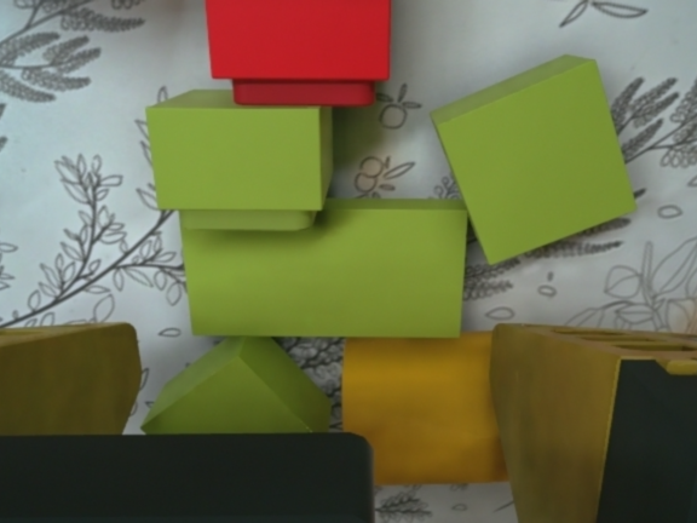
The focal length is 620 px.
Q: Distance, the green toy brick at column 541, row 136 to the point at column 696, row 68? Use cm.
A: 4.8
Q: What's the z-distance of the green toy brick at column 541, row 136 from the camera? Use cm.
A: 12.0
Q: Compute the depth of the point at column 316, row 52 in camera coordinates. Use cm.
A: 10.9
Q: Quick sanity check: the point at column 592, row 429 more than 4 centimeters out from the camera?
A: Yes
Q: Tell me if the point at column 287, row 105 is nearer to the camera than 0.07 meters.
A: No
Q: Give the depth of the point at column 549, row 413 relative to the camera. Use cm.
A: 8.9
